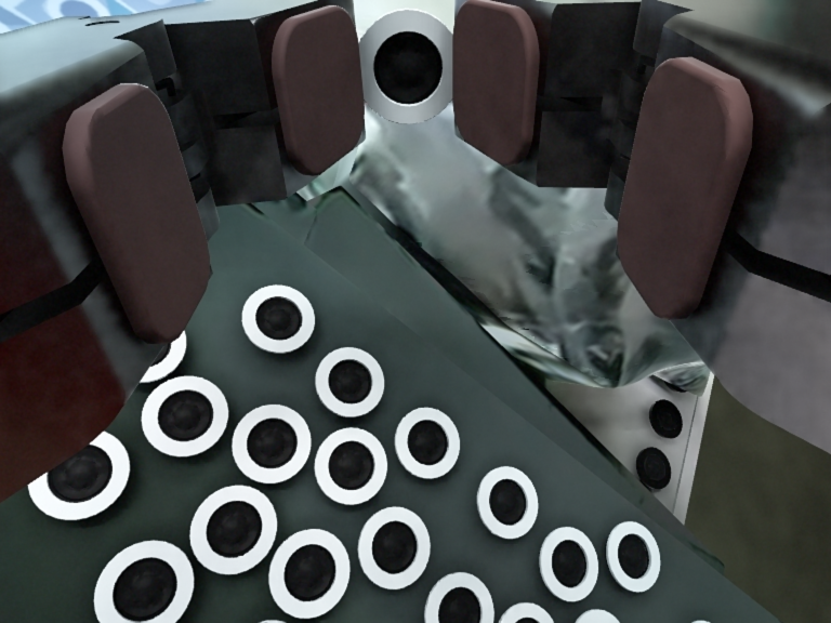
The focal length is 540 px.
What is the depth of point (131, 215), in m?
0.061
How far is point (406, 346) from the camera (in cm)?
22.6
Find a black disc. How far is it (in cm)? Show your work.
Pixel: (658, 477)
Opposite edges: (653, 447), (653, 488)
Size in the image = 488 - 447 = 41 px
Actual size ~ 2.4 cm
Distance = focal length * actual size / size in the image = 540 * 2.4 / 41 = 31.6 cm
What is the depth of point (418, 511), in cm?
20.6
